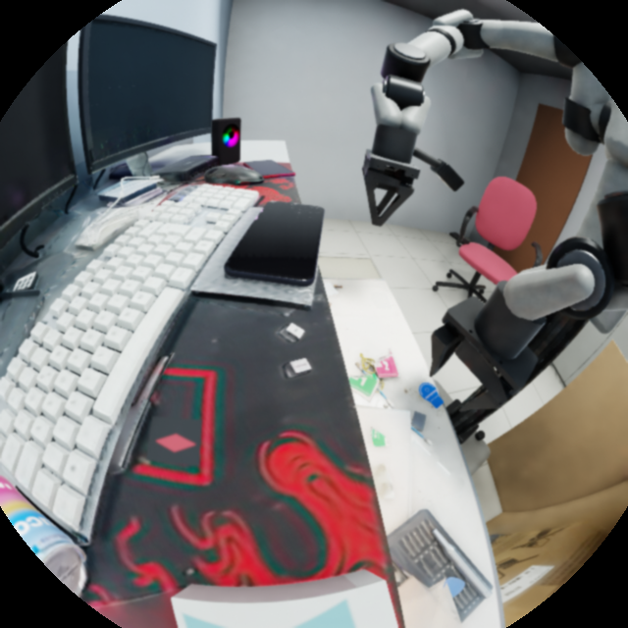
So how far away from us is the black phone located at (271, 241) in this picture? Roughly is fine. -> Approximately 9 inches
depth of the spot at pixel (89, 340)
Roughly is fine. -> Approximately 5 inches
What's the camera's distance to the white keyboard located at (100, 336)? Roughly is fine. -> Approximately 5 inches
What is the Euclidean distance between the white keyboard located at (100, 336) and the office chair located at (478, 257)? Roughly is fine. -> Approximately 74 inches
